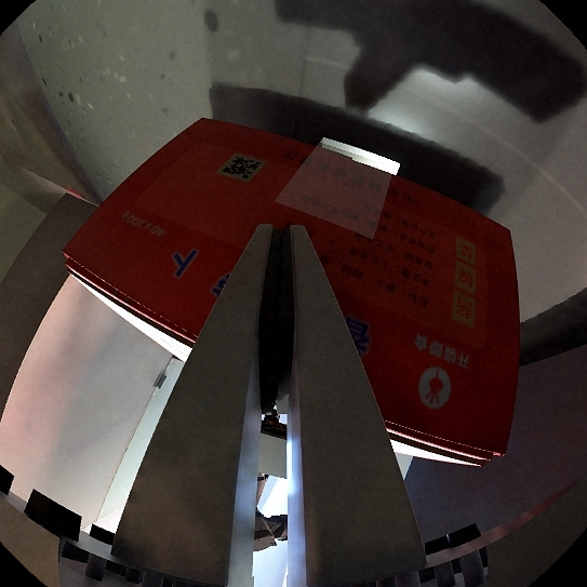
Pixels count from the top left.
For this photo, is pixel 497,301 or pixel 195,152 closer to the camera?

pixel 497,301

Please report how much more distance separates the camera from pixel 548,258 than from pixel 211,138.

0.8 inches

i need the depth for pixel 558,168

3.6 inches

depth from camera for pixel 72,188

17.5 inches

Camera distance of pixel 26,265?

15.5 inches

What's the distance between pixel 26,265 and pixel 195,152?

25.4 inches

